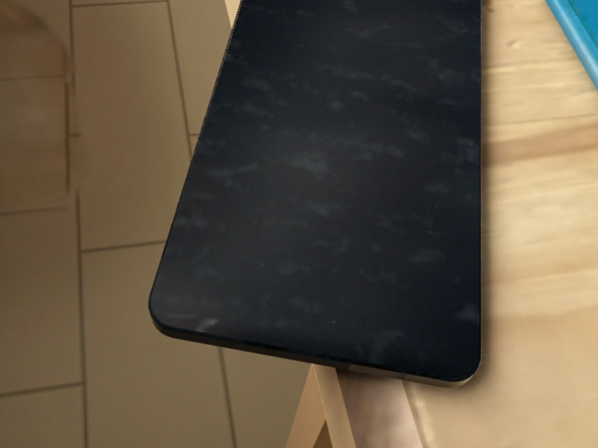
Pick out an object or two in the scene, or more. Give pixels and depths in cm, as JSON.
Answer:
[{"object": "black phone", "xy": [301, 192], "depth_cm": 16.1}]

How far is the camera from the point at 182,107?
1.260 metres

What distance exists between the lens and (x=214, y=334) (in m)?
0.139

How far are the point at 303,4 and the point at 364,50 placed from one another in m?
0.025

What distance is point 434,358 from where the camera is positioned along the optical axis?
0.462ft

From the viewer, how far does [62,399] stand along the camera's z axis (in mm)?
948

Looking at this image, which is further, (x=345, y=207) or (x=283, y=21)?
(x=283, y=21)

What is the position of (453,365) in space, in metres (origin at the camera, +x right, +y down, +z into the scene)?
(0.033, 0.030, 0.140)

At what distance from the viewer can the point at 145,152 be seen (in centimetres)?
119.6

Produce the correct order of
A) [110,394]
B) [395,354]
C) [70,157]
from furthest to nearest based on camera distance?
[70,157]
[110,394]
[395,354]

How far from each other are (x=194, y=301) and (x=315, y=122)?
0.060m

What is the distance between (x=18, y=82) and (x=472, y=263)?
1282mm

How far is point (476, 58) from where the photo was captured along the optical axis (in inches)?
7.54

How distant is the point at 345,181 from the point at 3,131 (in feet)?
3.876

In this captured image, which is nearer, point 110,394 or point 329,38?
point 329,38

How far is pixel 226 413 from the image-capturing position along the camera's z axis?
3.146 ft

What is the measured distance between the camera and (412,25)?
197 mm

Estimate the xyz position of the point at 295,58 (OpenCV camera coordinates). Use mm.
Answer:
(-1, -47, 185)
